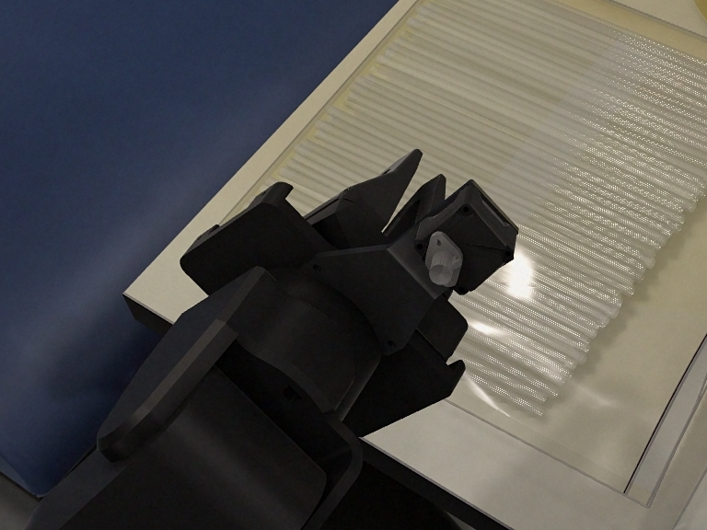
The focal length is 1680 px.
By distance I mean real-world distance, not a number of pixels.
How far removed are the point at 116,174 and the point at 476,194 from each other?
2.734ft

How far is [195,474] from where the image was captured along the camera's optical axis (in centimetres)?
55.2

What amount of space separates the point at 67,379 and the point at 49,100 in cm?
27.2

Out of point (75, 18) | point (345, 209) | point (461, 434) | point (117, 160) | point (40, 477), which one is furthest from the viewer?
point (75, 18)

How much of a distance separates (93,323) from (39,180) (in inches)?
5.88

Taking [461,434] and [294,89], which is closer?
[461,434]

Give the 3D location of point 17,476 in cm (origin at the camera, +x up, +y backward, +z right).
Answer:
(-15.9, -127.3, -25.3)

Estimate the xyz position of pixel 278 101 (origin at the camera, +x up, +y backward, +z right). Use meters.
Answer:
(0.135, -1.387, -0.062)

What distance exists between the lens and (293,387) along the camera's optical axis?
58.1cm

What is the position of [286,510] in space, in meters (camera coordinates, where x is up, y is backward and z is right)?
(-0.082, -0.562, -0.022)

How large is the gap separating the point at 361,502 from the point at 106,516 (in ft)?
3.250

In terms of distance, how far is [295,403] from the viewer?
0.587 meters

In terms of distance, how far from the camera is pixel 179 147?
4.496ft

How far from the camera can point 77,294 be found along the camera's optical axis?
1304 millimetres

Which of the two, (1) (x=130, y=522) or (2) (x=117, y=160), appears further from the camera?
(2) (x=117, y=160)

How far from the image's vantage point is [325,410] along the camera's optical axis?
1.913ft

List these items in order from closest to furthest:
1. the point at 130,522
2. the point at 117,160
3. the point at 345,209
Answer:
the point at 130,522 < the point at 345,209 < the point at 117,160

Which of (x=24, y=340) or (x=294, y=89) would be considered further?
(x=294, y=89)

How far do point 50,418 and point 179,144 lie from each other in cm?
25.4

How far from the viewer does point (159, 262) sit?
0.911 metres

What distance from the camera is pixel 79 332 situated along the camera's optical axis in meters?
1.289

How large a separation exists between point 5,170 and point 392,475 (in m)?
0.655

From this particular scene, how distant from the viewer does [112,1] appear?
1.479 m
